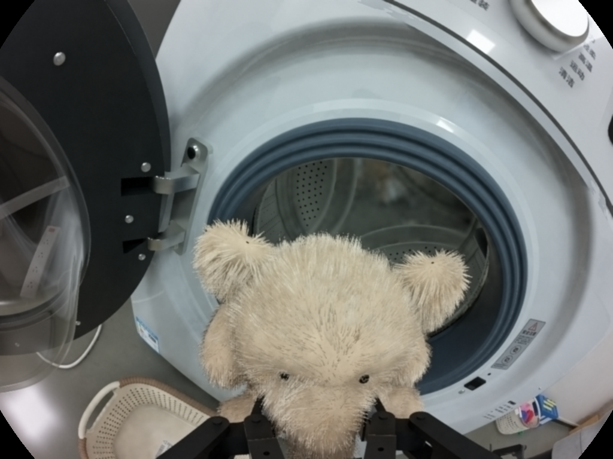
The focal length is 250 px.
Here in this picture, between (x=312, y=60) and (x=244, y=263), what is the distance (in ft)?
0.493

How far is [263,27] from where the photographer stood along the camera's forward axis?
133mm

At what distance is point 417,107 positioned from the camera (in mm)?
142

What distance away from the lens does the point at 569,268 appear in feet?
0.420

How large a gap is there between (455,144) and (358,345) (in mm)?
142

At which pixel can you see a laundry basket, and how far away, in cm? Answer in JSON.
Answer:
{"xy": [147, 428], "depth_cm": 31.6}

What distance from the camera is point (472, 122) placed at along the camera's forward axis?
5.17 inches

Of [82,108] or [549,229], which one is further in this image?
[549,229]

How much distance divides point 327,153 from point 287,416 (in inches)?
6.33

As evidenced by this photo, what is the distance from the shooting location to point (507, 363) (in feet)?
0.593

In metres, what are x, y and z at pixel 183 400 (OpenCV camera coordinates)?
(-0.211, 0.293, 0.312)

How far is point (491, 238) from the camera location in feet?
0.481

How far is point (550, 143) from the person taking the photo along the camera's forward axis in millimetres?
107

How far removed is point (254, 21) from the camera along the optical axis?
0.435 ft

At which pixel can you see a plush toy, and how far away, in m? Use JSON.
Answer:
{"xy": [323, 332], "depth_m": 0.090}

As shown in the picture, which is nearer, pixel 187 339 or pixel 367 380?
pixel 367 380

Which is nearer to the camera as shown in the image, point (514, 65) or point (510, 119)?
point (514, 65)

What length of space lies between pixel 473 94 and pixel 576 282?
0.194m

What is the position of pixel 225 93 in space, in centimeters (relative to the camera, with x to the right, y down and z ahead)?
(-6.8, -11.6, 17.8)
